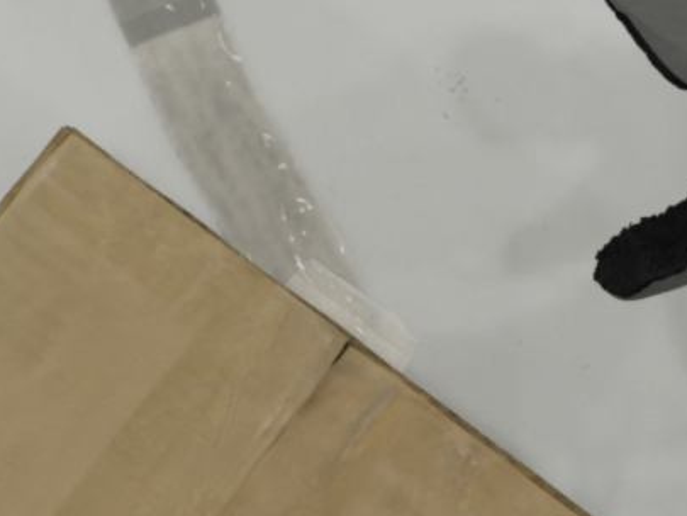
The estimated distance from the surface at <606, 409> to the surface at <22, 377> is 294 mm.
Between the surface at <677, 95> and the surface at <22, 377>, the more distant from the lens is the surface at <677, 95>.
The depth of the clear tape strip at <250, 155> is 659 mm.
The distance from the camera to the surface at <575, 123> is 686 mm.
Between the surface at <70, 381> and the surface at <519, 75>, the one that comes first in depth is the surface at <70, 381>.
